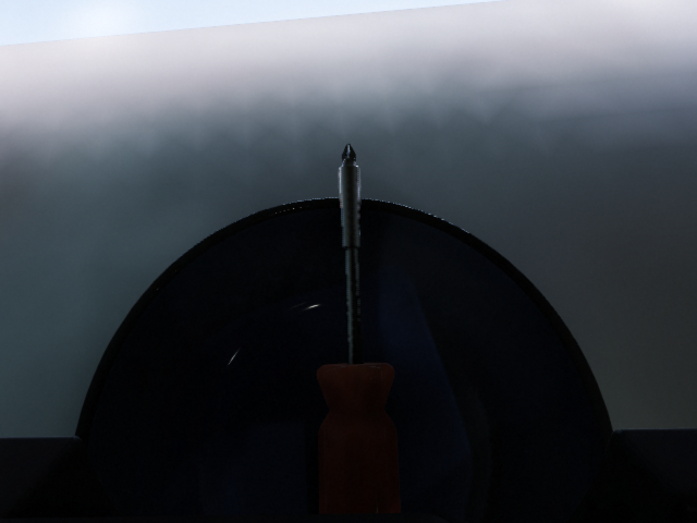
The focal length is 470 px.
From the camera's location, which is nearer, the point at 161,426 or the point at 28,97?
the point at 161,426

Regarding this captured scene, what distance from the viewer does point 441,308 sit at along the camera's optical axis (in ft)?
0.710

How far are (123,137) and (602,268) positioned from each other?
30.0cm

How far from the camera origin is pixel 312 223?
20.6cm

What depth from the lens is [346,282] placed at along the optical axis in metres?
0.188

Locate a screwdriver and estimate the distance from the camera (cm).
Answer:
[347,471], 16.5 cm

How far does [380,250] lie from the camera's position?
8.44 inches

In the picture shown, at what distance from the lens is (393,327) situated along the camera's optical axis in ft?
0.745

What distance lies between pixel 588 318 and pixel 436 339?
0.289ft

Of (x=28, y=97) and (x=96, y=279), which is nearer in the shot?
(x=96, y=279)

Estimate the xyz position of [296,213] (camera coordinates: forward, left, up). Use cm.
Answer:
(19.7, 2.2, 2.0)

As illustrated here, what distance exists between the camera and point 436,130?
0.995ft

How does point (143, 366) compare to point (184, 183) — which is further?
point (184, 183)

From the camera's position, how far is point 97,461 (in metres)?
0.165

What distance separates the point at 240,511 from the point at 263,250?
111mm

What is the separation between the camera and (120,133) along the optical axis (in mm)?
304

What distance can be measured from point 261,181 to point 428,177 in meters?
0.102

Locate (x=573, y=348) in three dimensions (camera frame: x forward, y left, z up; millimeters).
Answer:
(169, -81, -31)
